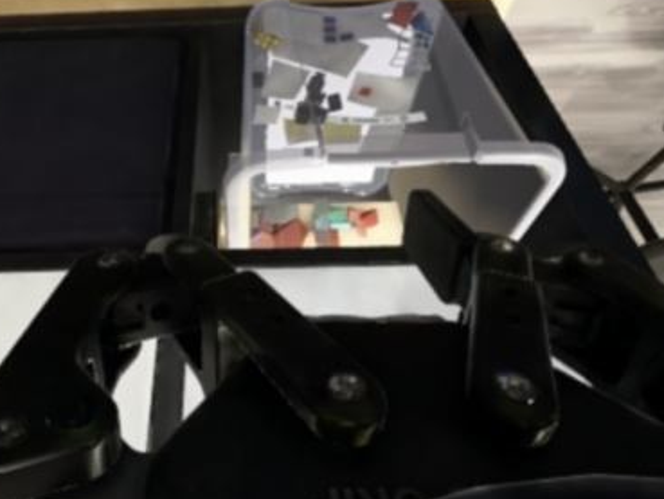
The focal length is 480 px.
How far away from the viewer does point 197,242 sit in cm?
11.3

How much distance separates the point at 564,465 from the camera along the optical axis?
78 mm

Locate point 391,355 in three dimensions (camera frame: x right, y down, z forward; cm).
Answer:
(0.8, 1.8, 9.2)

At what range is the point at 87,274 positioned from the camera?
0.315ft

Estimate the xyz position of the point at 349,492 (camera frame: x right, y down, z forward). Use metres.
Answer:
(0.001, 0.031, 0.067)

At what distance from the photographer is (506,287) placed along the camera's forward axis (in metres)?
0.10

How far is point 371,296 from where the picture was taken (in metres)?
0.40

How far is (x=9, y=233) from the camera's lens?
385 millimetres

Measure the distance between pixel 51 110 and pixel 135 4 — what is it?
19.7 centimetres

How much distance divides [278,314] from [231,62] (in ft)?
2.01

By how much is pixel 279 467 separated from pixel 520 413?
3.5cm

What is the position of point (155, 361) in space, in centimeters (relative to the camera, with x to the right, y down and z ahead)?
(-13.7, 8.3, 34.5)

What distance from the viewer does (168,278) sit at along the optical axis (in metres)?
0.11

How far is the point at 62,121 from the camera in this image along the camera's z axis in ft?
1.52

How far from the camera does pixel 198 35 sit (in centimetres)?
55.1
